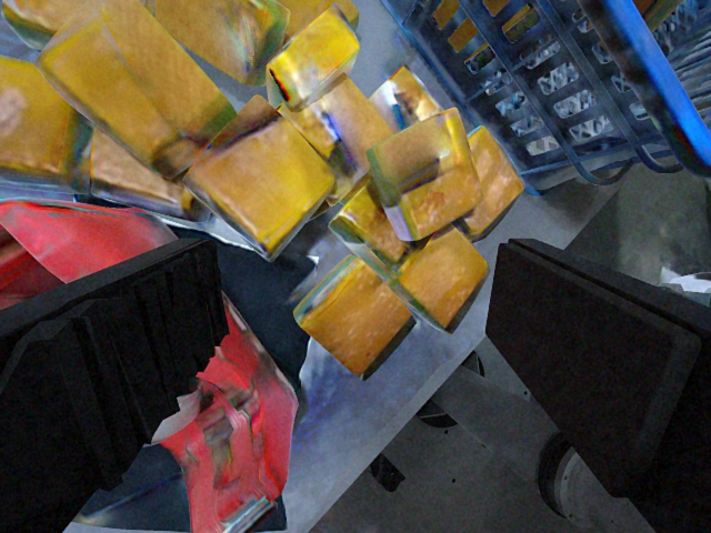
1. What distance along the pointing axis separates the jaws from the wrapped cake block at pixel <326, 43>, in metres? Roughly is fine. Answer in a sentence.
The along-axis distance from the fingertips to the wrapped cake block at pixel <326, 43> works out to 0.17 m.
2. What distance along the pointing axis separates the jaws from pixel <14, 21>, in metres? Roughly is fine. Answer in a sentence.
The along-axis distance from the fingertips to pixel <14, 21> works out to 0.16 m.
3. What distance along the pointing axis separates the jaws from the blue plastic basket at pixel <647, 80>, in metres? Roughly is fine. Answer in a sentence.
The along-axis distance from the fingertips to the blue plastic basket at pixel <647, 80> works out to 0.13 m.
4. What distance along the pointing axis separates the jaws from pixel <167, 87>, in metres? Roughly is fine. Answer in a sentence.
The along-axis distance from the fingertips to pixel <167, 87> works out to 0.11 m.
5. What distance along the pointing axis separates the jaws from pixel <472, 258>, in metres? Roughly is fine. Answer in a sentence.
The along-axis distance from the fingertips to pixel <472, 258> works out to 0.18 m.
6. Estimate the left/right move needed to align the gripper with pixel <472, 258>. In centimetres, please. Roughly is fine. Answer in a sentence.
The lateral move that lines the hand up with pixel <472, 258> is 11 cm to the right.
